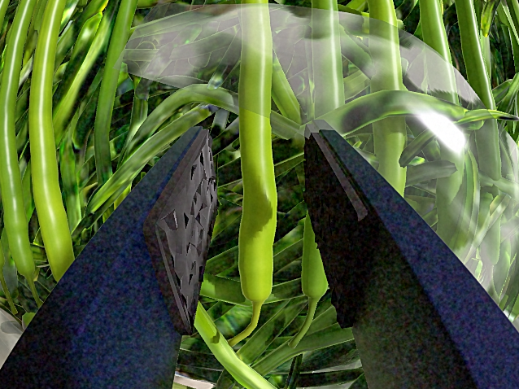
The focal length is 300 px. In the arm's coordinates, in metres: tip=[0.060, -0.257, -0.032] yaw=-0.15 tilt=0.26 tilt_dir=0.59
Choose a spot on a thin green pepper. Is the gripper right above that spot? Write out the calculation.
Thin green pepper: at (428, 4)
Going straight down, the gripper lands at: (249, 155)
Gap right in the picture ≈ 0.085 m
Gap up in the picture ≈ 0.063 m
Picture right, in the arm's axes = (cos(yaw), sin(yaw)) = (cos(-0.15), sin(-0.15)) = (0.989, -0.149)
Picture up, in the arm's axes = (-sin(yaw), cos(yaw)) = (0.149, 0.989)
Move = gap right · picture right + gap up · picture up = 0.085 · (0.989, -0.149) + 0.063 · (0.149, 0.989) = (0.093, 0.050) m
New position = tip + move = (0.060, -0.257) + (0.093, 0.050) = (0.153, -0.207) m
Distance to move = √(0.093² + 0.050²) = 0.106 m
Lined up (within 0.02 m)? 0.106 ≥ 0.02, so no
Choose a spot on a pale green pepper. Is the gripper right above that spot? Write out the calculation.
Pale green pepper: at (262, 183)
Going straight down, the gripper lands at: (249, 155)
Gap right in the picture ≈ 0.004 m
Gap up in the picture ≈ -0.011 m
Picture right, in the arm's axes = (cos(yaw), sin(yaw)) = (cos(-0.15), sin(-0.15)) = (0.989, -0.149)
Picture up, in the arm's axes = (-sin(yaw), cos(yaw)) = (0.149, 0.989)
Move = gap right · picture right + gap up · picture up = 0.004 · (0.989, -0.149) + (-0.011) · (0.149, 0.989) = (0.002, -0.011) m
New position = tip + move = (0.060, -0.257) + (0.002, -0.011) = (0.062, -0.268) m
Distance to move = √(0.002² + (-0.011)²) = 0.011 m
Lined up (within 0.02 m)? 0.011 < 0.02, so yes
